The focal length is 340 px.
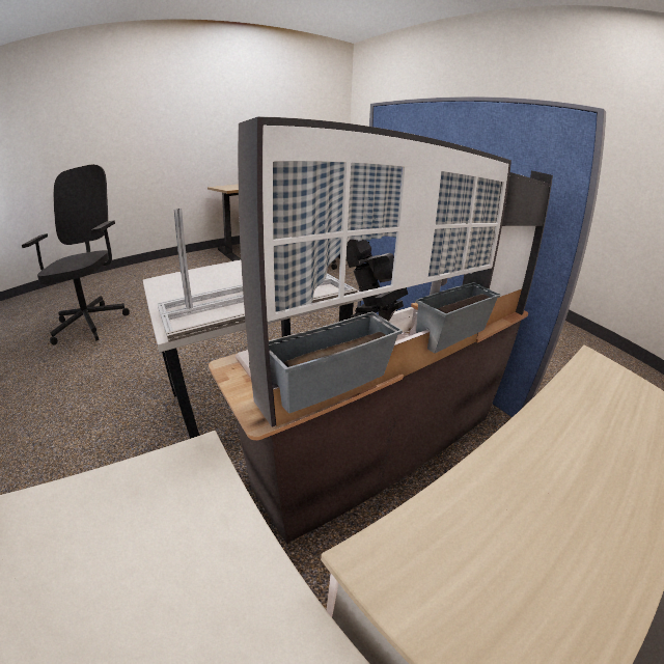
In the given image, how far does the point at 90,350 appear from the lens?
1719mm

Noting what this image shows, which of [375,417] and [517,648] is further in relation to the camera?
[375,417]

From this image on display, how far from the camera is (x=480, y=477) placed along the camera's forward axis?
0.442 metres

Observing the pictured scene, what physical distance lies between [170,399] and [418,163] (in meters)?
1.403

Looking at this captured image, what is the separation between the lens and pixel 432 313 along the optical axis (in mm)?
751

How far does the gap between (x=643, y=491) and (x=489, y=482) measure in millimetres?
325

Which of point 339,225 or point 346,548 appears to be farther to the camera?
point 339,225

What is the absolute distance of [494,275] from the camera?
0.922 m

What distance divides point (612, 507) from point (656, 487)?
5.62 inches

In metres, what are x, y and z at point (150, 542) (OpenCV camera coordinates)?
(-0.287, 0.333, 0.406)

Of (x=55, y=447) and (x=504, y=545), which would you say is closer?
(x=504, y=545)

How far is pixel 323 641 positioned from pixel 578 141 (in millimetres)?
1438

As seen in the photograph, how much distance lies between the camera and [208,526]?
0.451 metres

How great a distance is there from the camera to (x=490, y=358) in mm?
1090

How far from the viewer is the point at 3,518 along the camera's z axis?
0.344 m

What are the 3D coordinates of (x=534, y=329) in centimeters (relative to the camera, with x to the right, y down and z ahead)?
(80.4, -1.0, 116.6)

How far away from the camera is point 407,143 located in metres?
0.508
